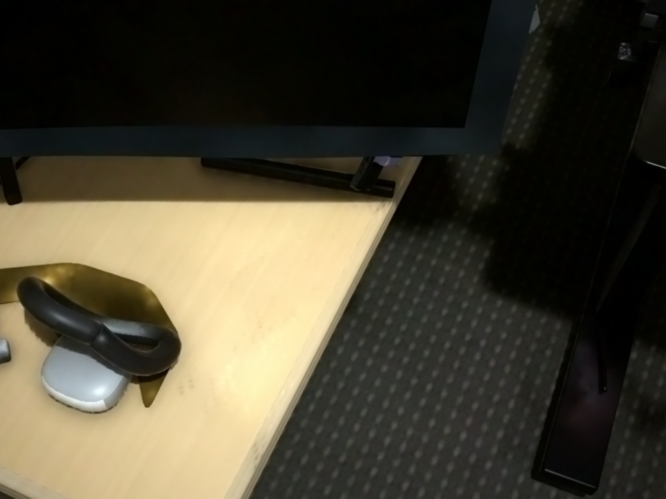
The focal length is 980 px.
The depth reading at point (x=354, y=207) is 77.8 centimeters.
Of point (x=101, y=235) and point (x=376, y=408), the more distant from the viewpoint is point (x=376, y=408).
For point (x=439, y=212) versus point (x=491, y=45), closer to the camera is point (x=491, y=45).
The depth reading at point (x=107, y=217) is 76.4 centimeters.
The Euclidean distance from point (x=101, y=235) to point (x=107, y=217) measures 1.7 centimeters.
